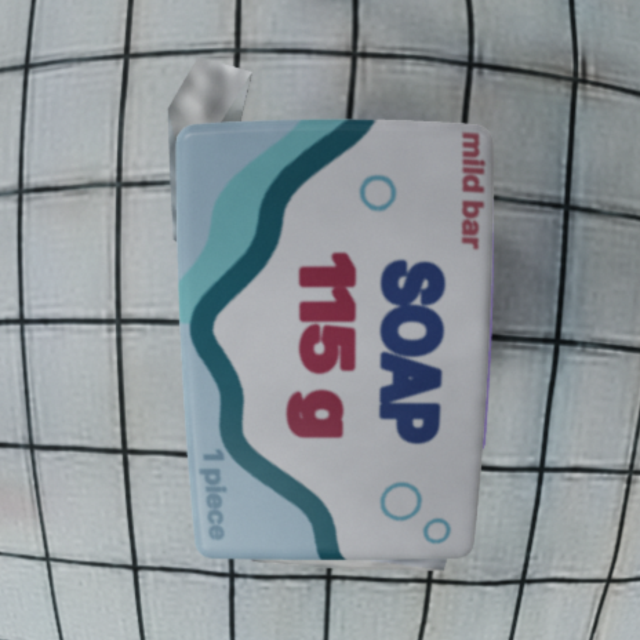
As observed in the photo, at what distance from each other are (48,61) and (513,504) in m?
0.229

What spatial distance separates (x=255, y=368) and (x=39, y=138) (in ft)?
0.486

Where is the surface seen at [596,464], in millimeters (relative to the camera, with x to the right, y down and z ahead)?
(101, 50, 211)

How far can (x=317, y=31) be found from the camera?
19.7 cm

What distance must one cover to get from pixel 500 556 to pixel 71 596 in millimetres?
170

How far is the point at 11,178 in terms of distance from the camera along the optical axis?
20.4cm

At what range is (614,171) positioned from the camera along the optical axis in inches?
7.86

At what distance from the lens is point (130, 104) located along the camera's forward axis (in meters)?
0.200

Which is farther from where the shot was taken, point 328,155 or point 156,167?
point 156,167

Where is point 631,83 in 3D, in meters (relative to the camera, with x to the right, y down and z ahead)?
(0.107, -0.088, 0.196)

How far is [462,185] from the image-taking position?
10.3cm

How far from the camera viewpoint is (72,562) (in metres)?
0.219

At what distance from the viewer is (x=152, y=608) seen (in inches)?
8.70

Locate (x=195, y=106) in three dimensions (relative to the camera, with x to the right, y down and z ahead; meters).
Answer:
(-0.024, -0.042, 0.117)

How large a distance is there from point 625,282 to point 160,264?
15.9cm

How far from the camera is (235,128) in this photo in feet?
0.337

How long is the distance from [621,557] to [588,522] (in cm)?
2.4

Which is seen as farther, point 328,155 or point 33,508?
point 33,508

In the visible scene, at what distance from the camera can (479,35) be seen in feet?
0.642

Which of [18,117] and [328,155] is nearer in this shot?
[328,155]

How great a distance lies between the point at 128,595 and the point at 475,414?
176mm
